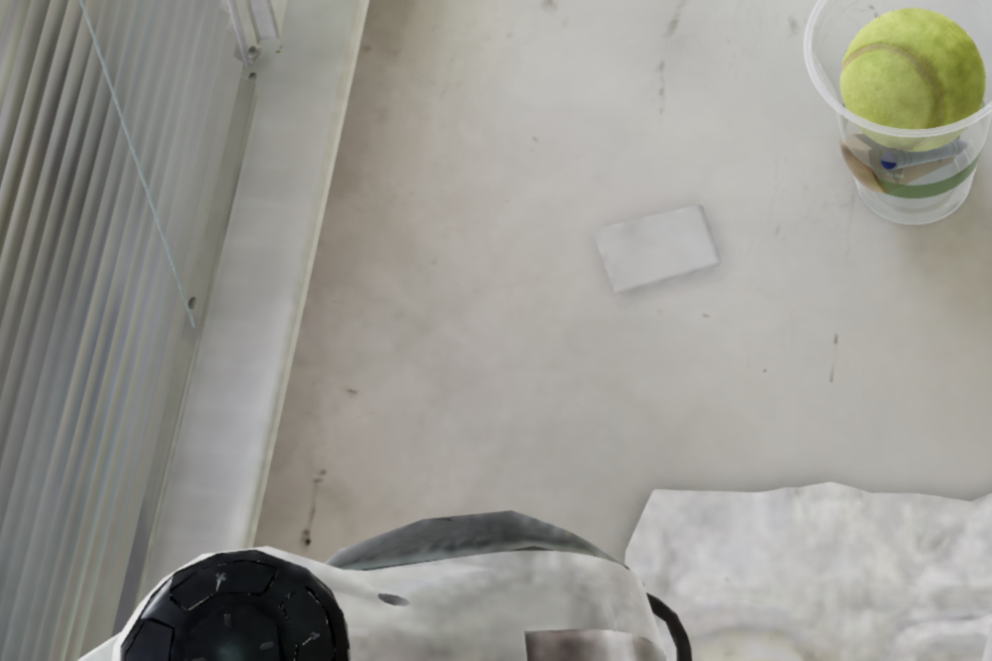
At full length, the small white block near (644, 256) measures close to 0.05 meters.
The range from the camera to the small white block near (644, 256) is 1.57 meters.
